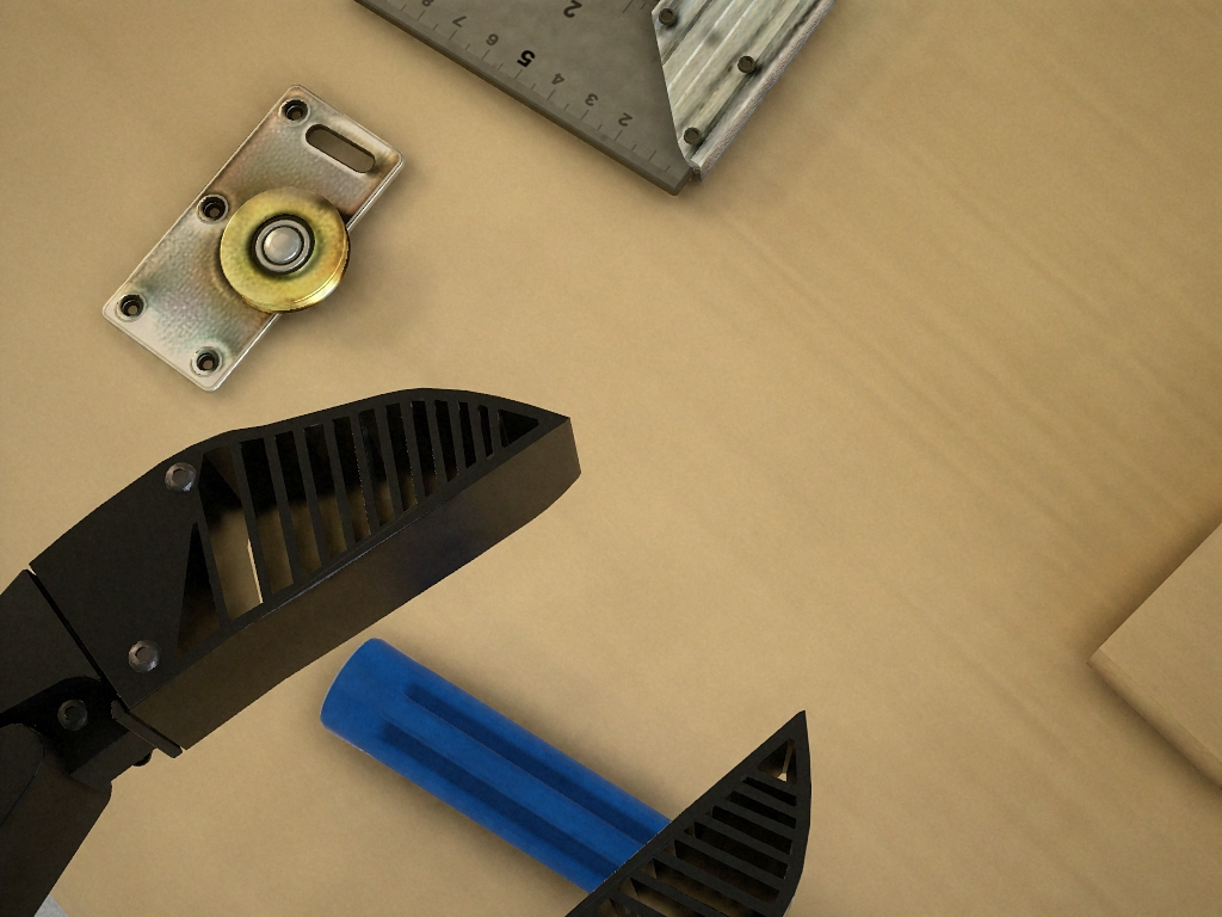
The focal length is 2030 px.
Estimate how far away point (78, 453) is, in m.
0.486
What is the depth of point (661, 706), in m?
0.460
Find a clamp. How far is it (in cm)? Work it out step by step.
Position in the image: (592, 818)
Endpoints: (463, 813), (518, 724)
Span in pixels = √((518 − 463)² + (813 − 724)²) = 105 px
Physical span ≈ 2.2 cm
Distance = focal length × physical span / span in pixels = 2030 × 2.2 / 105 = 42.5 cm
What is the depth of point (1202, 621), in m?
0.442
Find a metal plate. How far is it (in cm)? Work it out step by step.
Position in the image: (253, 260)
Endpoints: (163, 362), (363, 126)
Span in pixels = √((363 − 163)² + (362 − 126)²) = 309 px
Physical span ≈ 7.6 cm
Distance = focal length × physical span / span in pixels = 2030 × 7.6 / 309 = 49.9 cm
